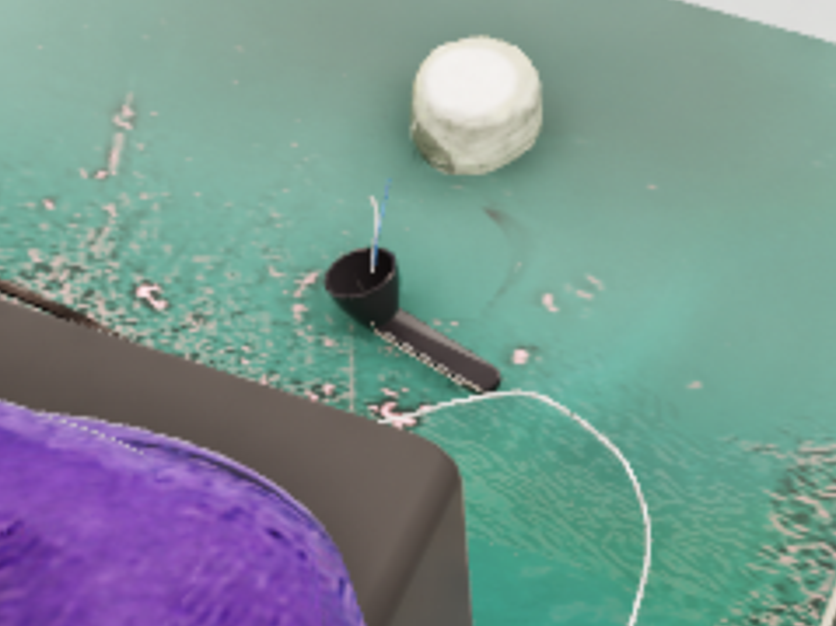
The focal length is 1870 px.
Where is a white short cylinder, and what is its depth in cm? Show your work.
Pixel: (498, 110)
Opposite edges: (475, 39), (475, 173)
Size in pixels = 173 − 39 = 134 px
True size ≈ 2.7 cm
Depth = focal length × true size / size in pixels = 1870 × 2.7 / 134 = 37.7 cm
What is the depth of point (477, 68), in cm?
35.4
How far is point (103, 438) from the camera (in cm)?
16.7
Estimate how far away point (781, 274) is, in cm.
33.7
